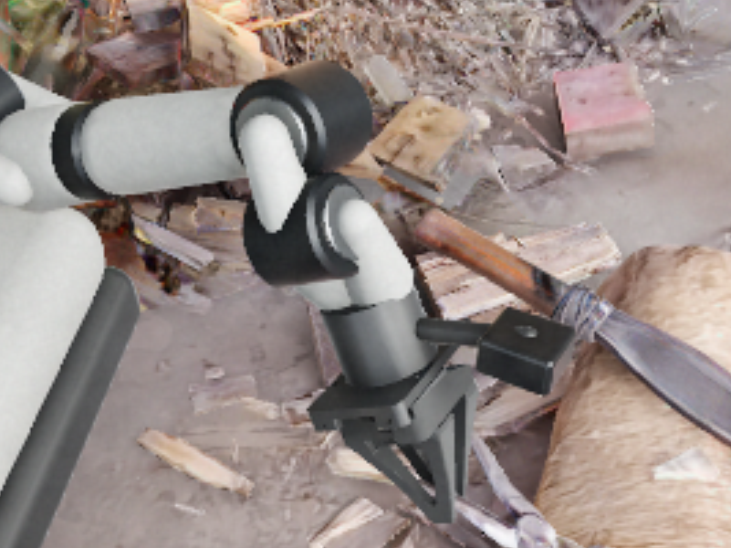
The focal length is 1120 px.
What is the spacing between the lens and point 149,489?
94.3 centimetres

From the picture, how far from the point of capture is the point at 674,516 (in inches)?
28.67

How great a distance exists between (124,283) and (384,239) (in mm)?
426

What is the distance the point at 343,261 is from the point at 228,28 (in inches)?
22.22

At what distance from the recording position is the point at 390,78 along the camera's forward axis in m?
1.221

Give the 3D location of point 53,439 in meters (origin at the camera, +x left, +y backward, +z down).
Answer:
(0.236, -0.855, 0.123)

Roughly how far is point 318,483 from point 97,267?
25.2cm

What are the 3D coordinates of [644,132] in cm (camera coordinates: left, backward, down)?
(-28.3, -114.1, -14.5)

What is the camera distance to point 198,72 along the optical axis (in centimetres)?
103.4

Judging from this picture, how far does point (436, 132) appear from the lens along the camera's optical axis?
3.733 feet

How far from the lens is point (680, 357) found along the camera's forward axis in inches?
31.56

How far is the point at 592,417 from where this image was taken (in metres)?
0.797

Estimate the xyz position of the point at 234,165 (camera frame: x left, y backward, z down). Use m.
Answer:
(0.075, -0.629, -0.062)

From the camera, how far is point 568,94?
1165mm

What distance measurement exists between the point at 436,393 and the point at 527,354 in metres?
0.070

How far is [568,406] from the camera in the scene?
815mm
